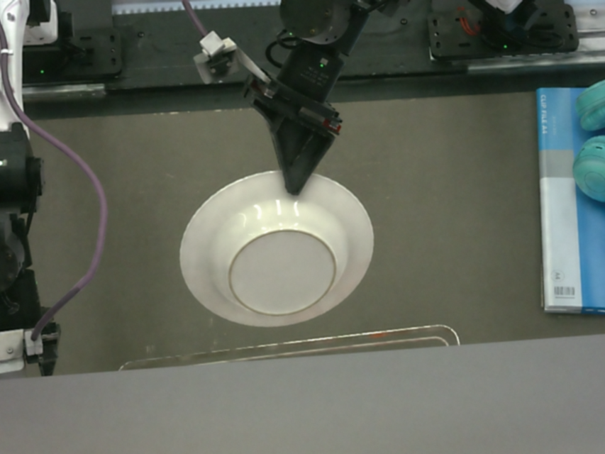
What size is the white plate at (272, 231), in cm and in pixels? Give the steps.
Physical size ≈ 21.1 cm
Opposite edges: (180, 248), (373, 248)
Size in pixels = 373 - 180 = 193 px
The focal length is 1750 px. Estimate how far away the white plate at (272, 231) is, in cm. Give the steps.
Depth = focal length × physical size / size in pixels = 1750 × 21.1 / 193 = 191.3 cm
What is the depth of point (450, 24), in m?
2.350
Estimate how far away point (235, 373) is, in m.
1.185
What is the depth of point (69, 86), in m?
2.310
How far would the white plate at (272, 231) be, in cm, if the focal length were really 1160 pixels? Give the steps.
Depth = focal length × physical size / size in pixels = 1160 × 21.1 / 193 = 126.8 cm
